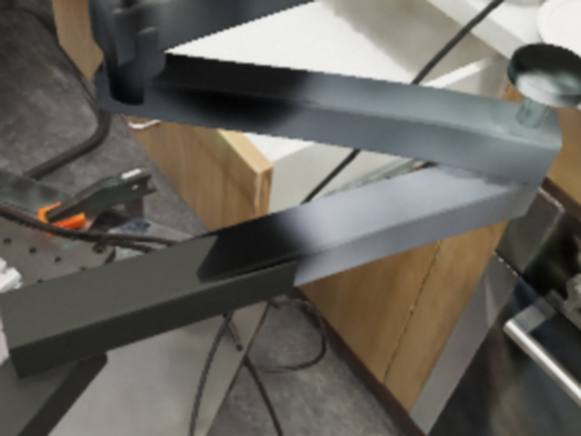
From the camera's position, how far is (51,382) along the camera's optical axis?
0.742ft

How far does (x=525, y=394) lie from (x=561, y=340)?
13.1cm

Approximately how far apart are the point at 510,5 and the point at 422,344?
0.581 meters

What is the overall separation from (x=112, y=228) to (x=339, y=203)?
44.0 centimetres

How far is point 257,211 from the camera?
627mm

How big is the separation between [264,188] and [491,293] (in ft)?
1.376

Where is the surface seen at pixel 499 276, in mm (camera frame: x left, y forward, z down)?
(-262, 867, 73)

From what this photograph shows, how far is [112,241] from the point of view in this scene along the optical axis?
52.7 centimetres

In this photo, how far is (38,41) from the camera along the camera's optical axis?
201.7 cm

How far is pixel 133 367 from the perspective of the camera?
0.563 metres

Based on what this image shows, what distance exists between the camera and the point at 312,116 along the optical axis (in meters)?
0.261

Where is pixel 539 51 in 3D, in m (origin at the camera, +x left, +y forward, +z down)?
(-0.089, 0.243, -0.059)

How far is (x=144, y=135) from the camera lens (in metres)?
0.782

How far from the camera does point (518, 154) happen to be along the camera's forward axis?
0.835 ft

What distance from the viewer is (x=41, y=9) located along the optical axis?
1.447 meters

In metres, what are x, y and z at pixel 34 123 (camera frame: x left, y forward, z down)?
(0.667, 1.791, -0.249)
